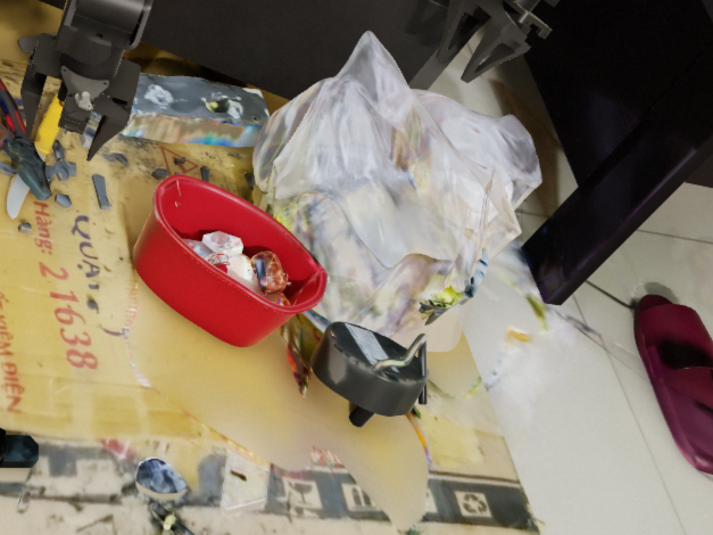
Between the red oval basket located at x=201, y=301 and the point at x=566, y=273, what's the distance?
(A) 9 cm (B) 54 cm (C) 16 cm (D) 30 cm
Answer: B
The point at x=271, y=410 and the maroon slipper located at x=676, y=351: which is further from the camera?
(A) the point at x=271, y=410 (B) the maroon slipper located at x=676, y=351
Answer: B
The point at x=566, y=273: more than 130 cm from the lens or not?
(A) No (B) Yes
Answer: B
What depth does the camera see the red oval basket located at x=201, y=301 at?
(A) 318 cm (B) 199 cm
Answer: B
